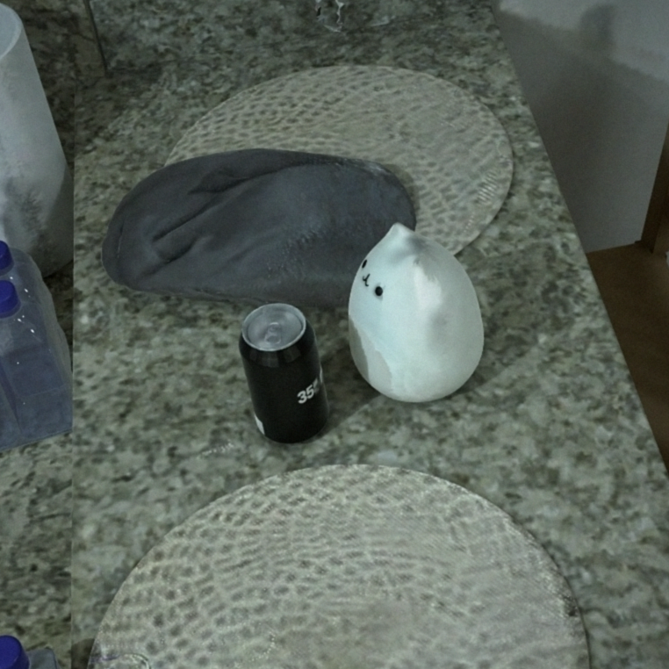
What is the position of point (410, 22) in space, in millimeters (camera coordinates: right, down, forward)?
(91, -374, 1684)

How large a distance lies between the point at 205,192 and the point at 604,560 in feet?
1.79

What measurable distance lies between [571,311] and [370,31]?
527 mm

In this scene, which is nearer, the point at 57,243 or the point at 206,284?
the point at 206,284

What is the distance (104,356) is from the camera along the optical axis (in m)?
1.35

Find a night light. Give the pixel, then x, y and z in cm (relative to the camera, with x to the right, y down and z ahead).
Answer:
(398,294), at (5.4, -3.4, 118.5)

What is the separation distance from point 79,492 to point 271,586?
20.9 cm

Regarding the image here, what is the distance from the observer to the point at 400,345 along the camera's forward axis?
1.20 metres

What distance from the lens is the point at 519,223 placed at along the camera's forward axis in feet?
4.64

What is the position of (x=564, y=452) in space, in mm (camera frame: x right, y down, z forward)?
(197, 101, 1205)

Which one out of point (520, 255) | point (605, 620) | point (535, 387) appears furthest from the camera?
point (520, 255)

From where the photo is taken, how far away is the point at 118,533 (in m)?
1.20

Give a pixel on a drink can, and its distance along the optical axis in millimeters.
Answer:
(296, 378), 1184 millimeters

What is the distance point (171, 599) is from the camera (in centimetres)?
114.2

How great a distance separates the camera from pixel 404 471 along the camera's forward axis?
3.958ft

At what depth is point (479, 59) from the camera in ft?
5.30

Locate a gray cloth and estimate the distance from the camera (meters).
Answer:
(276, 230), 1.348 meters

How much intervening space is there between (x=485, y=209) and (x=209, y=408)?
0.36m

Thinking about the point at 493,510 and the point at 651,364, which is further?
the point at 651,364

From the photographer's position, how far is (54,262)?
1611 millimetres
